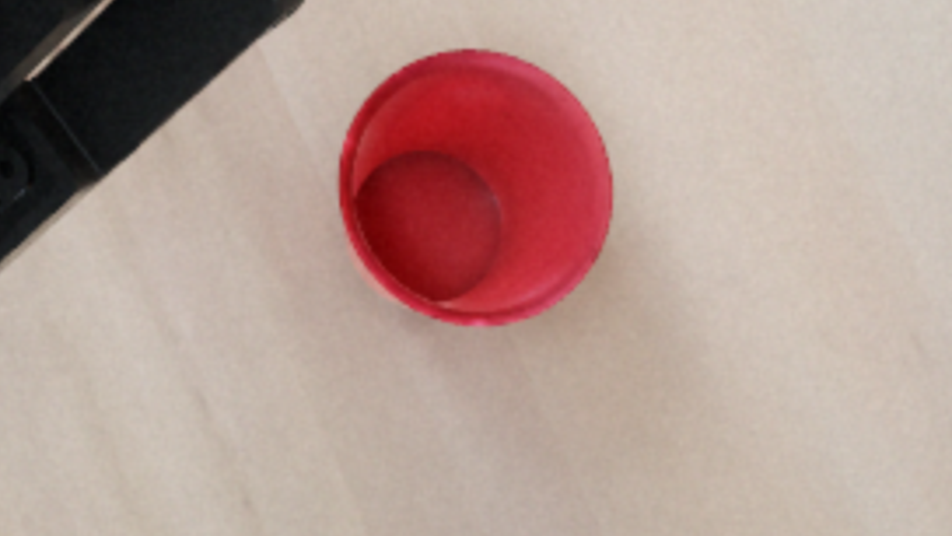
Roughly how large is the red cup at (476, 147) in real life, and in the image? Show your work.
Actual size ≈ 7.6 cm
Edges: (476, 49), (476, 324)
Size in pixels = 324 - 49 = 275 px
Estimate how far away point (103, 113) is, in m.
0.353
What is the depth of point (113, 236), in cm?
65.7
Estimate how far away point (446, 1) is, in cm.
68.9
